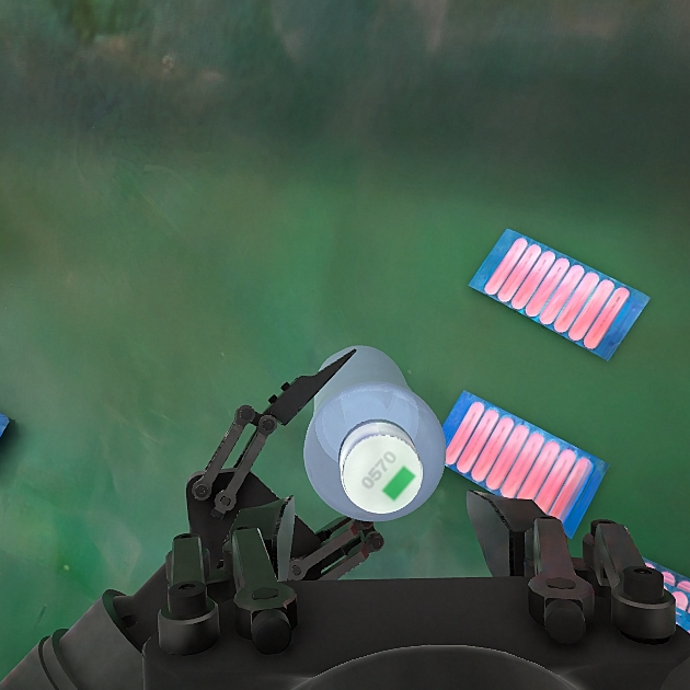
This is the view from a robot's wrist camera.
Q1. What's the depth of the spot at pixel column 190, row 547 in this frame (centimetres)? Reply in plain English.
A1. It's roughly 14.3cm from the lens.

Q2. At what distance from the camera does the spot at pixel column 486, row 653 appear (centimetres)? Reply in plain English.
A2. Approximately 8.7cm.

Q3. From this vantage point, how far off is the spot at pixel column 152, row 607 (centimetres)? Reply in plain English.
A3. Roughly 33.6cm from the viewpoint.

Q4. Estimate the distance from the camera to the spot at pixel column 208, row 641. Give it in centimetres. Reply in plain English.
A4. It's 11.2cm away.

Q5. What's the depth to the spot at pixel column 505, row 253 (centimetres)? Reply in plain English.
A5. Maybe 52.4cm.

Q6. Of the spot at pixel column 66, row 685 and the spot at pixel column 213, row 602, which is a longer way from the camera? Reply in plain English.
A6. The spot at pixel column 66, row 685.

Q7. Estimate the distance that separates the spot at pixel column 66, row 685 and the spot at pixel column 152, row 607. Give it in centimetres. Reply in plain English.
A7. ~4.9cm

